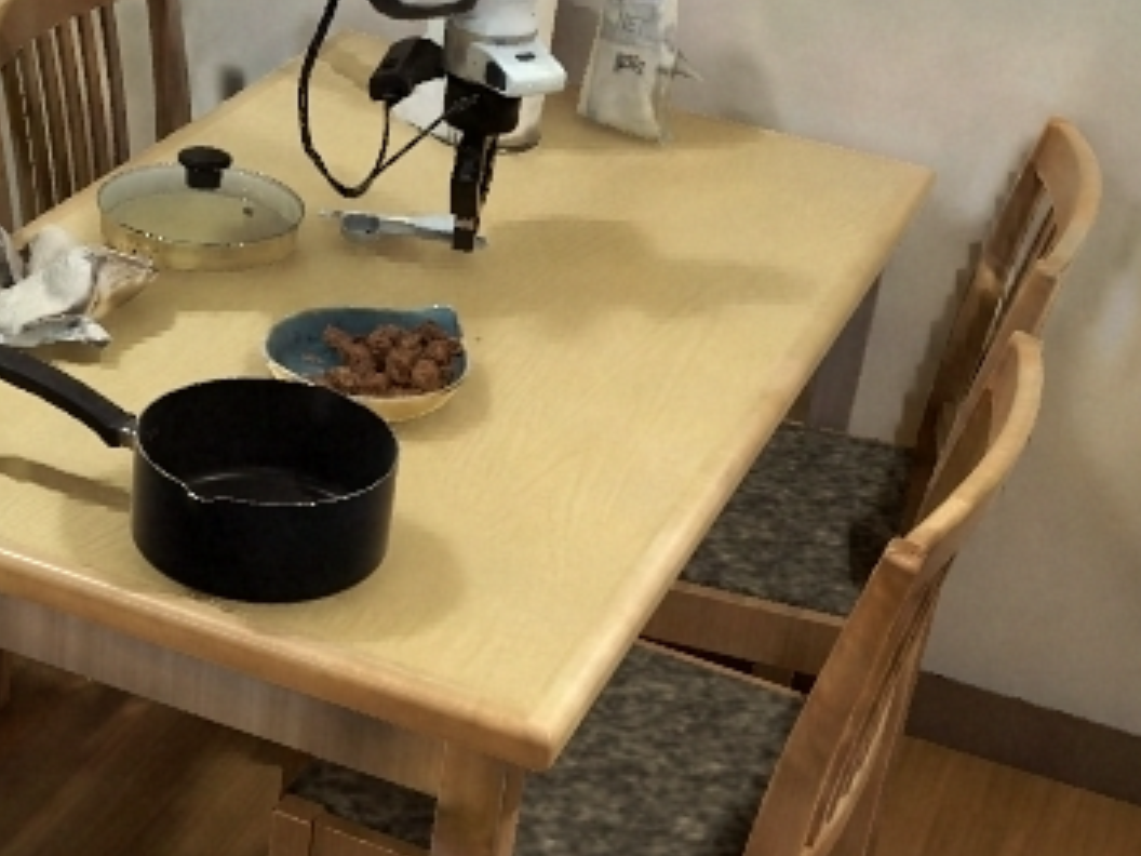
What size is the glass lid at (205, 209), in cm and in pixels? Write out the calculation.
Physical span ≈ 20.5 cm
Edge pixels: (98, 209), (304, 209)
Span in the image = 304 − 98 = 206 px
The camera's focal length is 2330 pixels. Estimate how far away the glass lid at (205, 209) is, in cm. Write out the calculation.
Distance = focal length × physical span / span in the image = 2330 × 20.5 / 206 = 231.9 cm
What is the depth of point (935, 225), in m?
2.751
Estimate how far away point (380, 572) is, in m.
1.803
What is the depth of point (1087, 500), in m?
2.826
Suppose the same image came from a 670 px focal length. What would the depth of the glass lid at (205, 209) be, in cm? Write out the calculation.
Distance = focal length × physical span / span in the image = 670 × 20.5 / 206 = 66.7 cm
